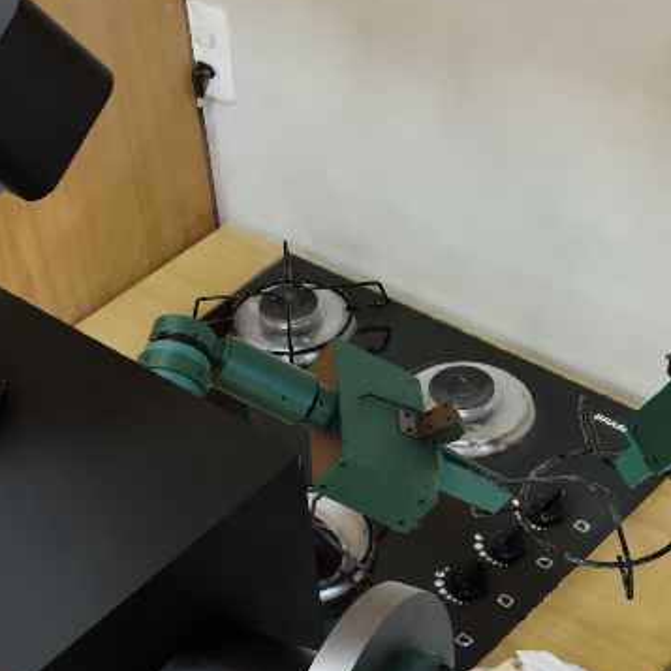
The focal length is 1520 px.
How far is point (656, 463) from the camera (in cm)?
109.4
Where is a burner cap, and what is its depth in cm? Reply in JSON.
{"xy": [470, 393], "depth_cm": 151.1}
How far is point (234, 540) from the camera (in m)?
0.643
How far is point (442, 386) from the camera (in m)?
1.527
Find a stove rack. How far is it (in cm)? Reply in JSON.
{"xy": [611, 502], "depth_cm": 121.8}
